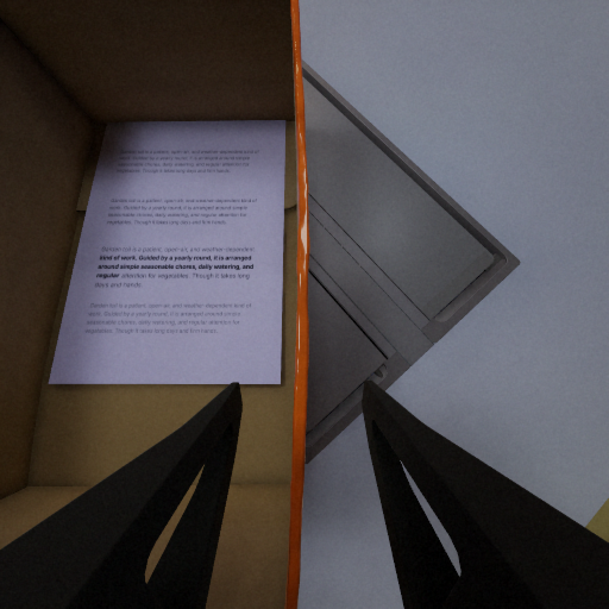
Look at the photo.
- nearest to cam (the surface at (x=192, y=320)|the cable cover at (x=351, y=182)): The surface at (x=192, y=320)
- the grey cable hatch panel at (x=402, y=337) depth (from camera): 260 millimeters
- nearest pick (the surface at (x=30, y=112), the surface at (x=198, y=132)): The surface at (x=30, y=112)
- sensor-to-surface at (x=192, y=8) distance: 202 millimeters
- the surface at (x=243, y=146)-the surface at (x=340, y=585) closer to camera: The surface at (x=340, y=585)
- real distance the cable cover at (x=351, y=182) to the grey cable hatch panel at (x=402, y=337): 186 millimeters
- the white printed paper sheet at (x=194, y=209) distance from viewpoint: 271 millimeters
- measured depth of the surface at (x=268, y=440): 227 millimeters
